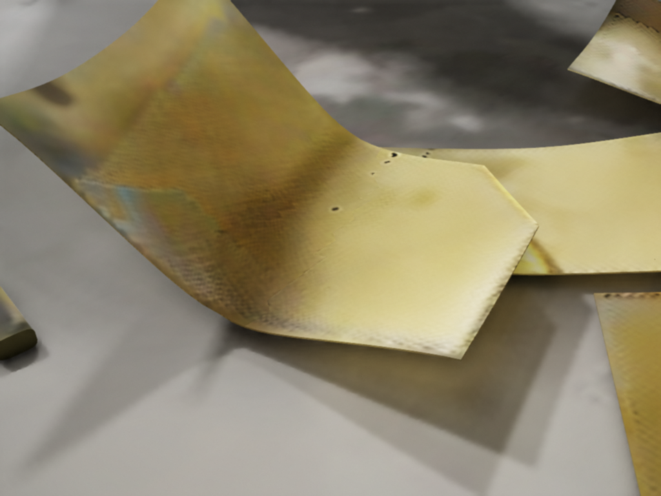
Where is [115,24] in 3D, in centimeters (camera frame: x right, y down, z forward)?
(-8.1, -8.4, 29.9)

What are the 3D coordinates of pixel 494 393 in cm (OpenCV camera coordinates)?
(3.0, 2.6, 14.4)

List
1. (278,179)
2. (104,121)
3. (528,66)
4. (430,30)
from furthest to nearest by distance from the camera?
(430,30) → (528,66) → (278,179) → (104,121)

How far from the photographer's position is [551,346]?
154 mm

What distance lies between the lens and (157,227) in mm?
154

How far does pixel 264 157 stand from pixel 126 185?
1.45 inches

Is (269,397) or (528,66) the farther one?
(528,66)

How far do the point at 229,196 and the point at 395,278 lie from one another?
0.041 metres

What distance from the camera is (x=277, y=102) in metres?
0.191

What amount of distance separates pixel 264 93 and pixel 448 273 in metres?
0.069

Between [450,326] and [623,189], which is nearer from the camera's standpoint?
[450,326]

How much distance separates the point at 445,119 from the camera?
23.2 centimetres

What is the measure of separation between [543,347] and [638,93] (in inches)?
4.12

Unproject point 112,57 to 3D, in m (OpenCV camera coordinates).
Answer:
(-0.046, -0.040, 0.167)

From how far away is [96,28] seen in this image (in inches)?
11.62

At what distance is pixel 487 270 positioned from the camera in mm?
149

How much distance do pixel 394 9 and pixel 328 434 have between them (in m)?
0.214

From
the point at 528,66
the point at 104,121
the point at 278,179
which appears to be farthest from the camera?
the point at 528,66

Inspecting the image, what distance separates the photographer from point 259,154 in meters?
0.178

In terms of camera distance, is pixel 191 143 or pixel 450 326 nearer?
pixel 450 326

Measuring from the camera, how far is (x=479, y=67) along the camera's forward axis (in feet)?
0.860

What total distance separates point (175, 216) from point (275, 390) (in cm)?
4.0

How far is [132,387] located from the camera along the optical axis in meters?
0.146
